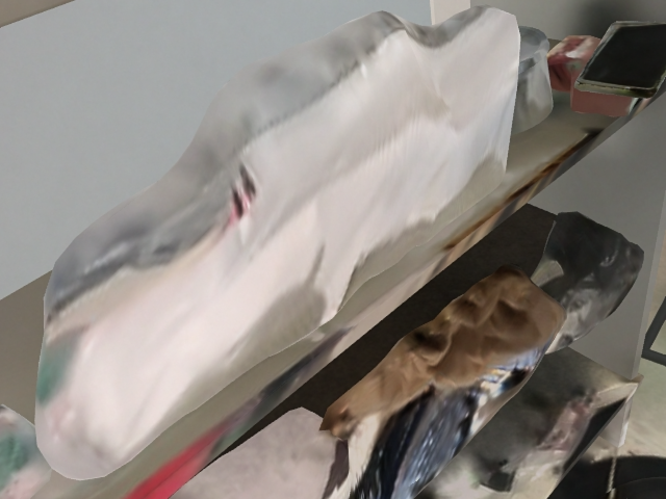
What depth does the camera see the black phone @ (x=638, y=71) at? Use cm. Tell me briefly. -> Somewhere near 60.6 cm.
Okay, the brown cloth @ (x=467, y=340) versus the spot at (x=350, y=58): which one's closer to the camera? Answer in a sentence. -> The spot at (x=350, y=58) is the nearer one.
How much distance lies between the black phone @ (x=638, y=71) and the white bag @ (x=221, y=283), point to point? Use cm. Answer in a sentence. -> I'd say 47.4 cm.
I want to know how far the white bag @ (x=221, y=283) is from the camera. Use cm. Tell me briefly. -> About 40.9 cm.
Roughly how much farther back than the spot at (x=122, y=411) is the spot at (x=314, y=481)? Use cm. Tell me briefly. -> Looks like 17.1 cm.
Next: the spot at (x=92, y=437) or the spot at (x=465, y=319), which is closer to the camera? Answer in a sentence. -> The spot at (x=92, y=437) is nearer the lens.
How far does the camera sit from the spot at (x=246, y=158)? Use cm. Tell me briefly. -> Approximately 40.4 cm.
